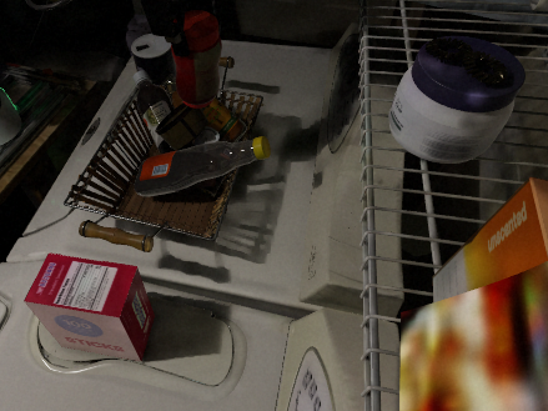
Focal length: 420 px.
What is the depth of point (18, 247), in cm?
81.8
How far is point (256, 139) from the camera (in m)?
0.658
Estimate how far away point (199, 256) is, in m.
0.708
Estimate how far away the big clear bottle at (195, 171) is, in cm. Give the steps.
Real size ≈ 7.0 cm
Edge pixels: (191, 147), (198, 187)
Size in the image = √((198 − 191)² + (187 − 147)²) = 41 px
Distance = focal length × real size / size in the image = 420 × 7.0 / 41 = 71.7 cm
